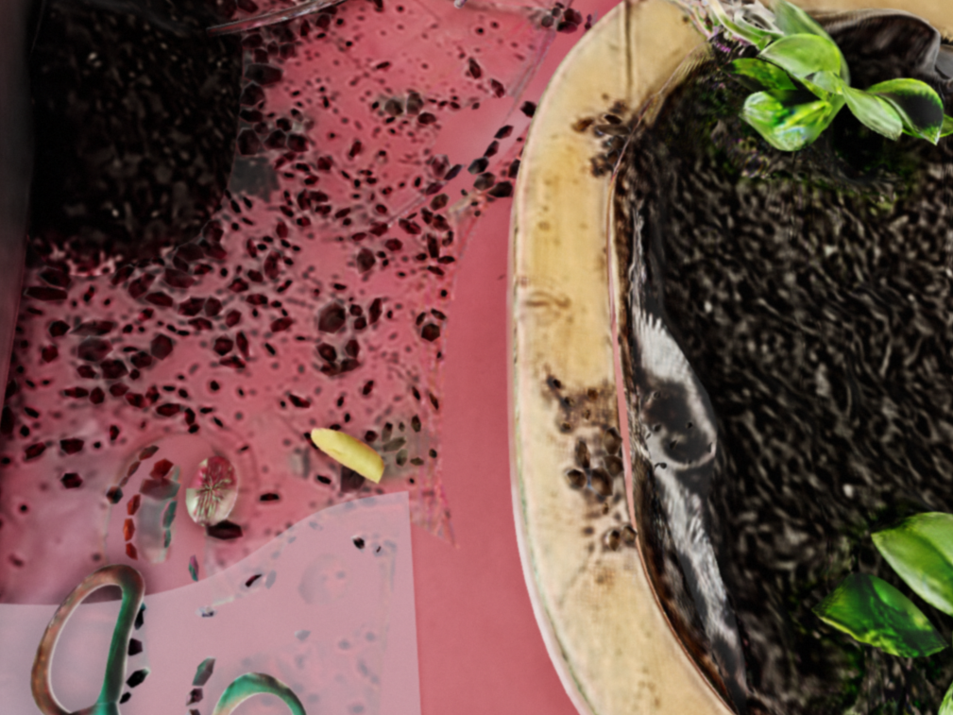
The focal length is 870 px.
- the small oval disc at (218,479) physical width: 1.8 centimetres.
- the small oval disc at (218,479) distance from viewpoint: 30.6 centimetres.
- the small oval disc at (218,479)–the small yellow plant fragment at (365,458) distance: 5.1 centimetres.
